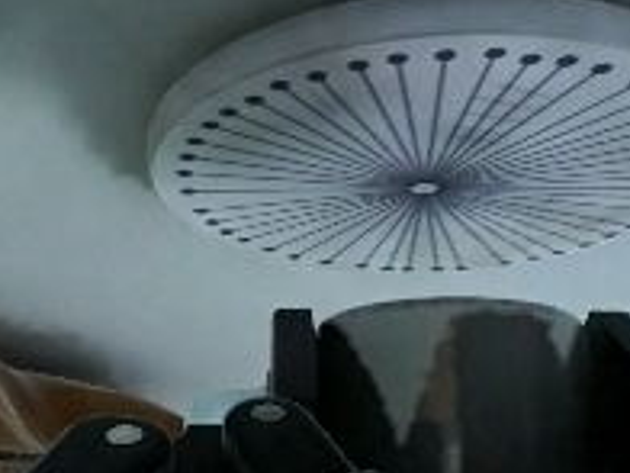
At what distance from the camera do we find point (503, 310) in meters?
0.146

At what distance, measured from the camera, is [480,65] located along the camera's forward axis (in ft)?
0.455

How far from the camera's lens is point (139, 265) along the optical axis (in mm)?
247

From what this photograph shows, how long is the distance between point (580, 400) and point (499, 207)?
0.051 metres

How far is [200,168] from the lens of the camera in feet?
0.557

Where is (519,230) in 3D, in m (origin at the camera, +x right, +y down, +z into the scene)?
(0.042, -0.001, 0.200)

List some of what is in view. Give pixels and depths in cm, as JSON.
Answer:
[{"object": "white round disc", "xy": [512, 117], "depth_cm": 15.3}]

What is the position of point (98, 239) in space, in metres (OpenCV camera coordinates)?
(-0.054, 0.001, 0.229)

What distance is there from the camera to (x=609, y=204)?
0.187 m

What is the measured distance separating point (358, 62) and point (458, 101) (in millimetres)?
20

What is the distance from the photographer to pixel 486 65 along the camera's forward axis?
0.456 feet

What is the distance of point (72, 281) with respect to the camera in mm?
260

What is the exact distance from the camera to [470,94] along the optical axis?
14.7 centimetres
